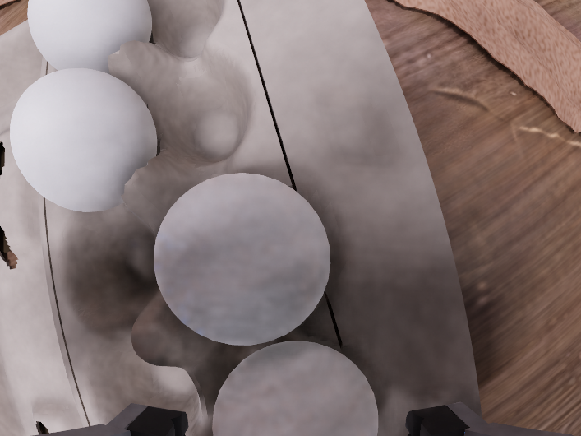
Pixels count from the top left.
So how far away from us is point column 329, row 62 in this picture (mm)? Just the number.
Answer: 99
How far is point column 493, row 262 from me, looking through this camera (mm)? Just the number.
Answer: 129
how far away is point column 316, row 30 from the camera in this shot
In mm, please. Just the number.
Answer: 101
